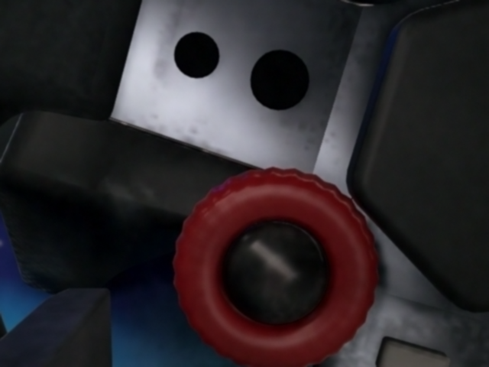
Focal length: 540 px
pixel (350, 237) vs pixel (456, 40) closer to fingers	Pixel (350, 237).
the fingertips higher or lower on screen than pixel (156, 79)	Lower.
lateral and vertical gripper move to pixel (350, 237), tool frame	10 mm right and 15 mm up.
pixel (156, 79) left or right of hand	Left.
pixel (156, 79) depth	106 mm.
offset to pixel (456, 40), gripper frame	30 mm right, 52 mm up and 14 mm forward.
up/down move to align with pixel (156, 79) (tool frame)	45 mm up.
